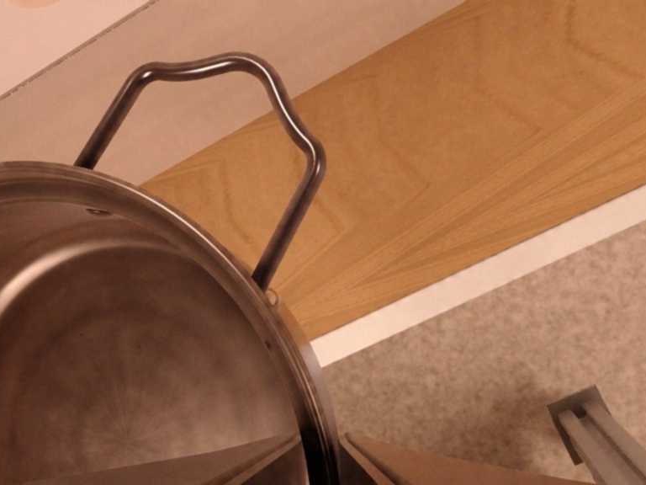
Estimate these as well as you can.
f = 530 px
Q: Calculate the distance from the spot at pixel (x=29, y=49) to the spot at pixel (x=44, y=354). Answer in mm.
A: 79 millimetres
Q: If I'm looking through this camera, how far away is the spot at pixel (x=44, y=354) in mm?
A: 112 millimetres
Q: Find how much deeper the spot at pixel (x=291, y=157) is than the spot at pixel (x=29, y=49) in this image. Answer in mm.
A: 89 millimetres
Q: Assess if the spot at pixel (x=7, y=177) is at a larger distance from the camera than the spot at pixel (x=42, y=397). Reply YES or NO.
A: NO
Q: ok so the spot at pixel (x=15, y=384) and the spot at pixel (x=533, y=149), which one is further away from the camera in this shot
A: the spot at pixel (x=533, y=149)
Q: In the actual world, the spot at pixel (x=7, y=177) is how far from the spot at pixel (x=15, y=384) in mm?
A: 53 millimetres
